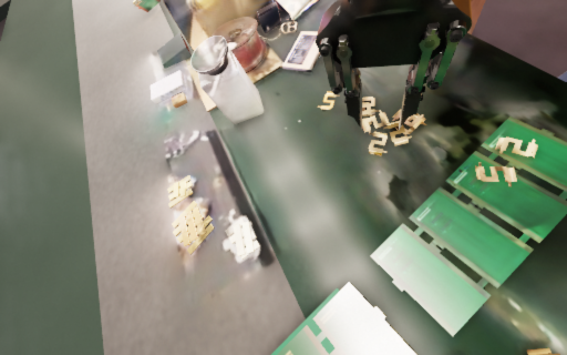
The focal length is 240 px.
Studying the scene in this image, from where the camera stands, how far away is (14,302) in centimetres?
32.8

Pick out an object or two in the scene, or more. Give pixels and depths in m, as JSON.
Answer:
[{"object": "green circuit board panel", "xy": [495, 257], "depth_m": 0.197}, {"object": "blue-grey box", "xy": [173, 53], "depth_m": 0.446}, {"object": "white bottle", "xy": [235, 98], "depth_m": 0.305}, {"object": "white framed small display", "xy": [298, 56], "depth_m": 0.359}]

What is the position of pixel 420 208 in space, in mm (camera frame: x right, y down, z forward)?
(129, 29, 229)

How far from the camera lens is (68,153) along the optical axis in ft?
1.435

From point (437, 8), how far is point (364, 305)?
0.693ft

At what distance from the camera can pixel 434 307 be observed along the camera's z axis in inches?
7.70

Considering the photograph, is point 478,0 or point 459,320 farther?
point 478,0

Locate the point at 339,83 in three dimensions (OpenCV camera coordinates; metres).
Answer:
(0.047, -0.079, 0.205)

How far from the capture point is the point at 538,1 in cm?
114.1

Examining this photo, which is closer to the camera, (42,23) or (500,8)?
(42,23)

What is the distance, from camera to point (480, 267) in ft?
0.649

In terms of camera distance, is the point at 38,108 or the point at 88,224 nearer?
the point at 88,224

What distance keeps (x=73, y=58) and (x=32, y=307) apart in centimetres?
57.9

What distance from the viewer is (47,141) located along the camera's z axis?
47.6cm

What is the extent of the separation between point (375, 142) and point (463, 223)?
0.112 metres

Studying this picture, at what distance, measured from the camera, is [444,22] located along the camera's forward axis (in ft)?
0.467

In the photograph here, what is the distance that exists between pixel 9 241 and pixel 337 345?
51.4 centimetres

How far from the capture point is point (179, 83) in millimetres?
406
